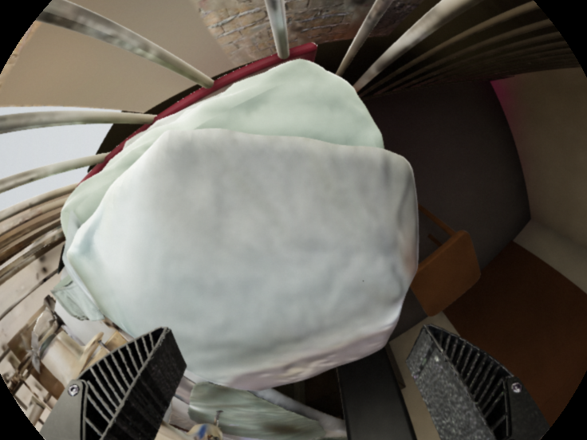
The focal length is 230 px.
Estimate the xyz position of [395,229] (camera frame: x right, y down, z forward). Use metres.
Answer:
(0.081, 0.007, 0.168)

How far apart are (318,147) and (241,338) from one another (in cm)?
19.5

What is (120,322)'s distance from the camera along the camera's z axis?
212 mm

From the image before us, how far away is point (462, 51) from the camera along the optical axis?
0.31 m

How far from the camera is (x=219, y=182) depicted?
0.512 feet

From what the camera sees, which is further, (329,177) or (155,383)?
(329,177)

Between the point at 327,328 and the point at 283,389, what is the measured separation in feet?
3.28

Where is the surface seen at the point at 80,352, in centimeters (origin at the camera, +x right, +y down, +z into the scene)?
(-48.7, 30.1, 28.7)

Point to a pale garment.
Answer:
[174,250]

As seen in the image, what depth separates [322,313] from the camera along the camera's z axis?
0.641ft

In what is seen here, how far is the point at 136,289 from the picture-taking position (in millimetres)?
191

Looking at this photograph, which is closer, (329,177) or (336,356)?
(329,177)

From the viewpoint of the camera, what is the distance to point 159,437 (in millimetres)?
296

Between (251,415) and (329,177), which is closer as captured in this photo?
(329,177)

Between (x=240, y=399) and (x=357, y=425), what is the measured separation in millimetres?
322

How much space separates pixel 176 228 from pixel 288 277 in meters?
0.10

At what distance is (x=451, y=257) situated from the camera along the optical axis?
676 millimetres

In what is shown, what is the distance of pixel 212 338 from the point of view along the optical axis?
209 millimetres
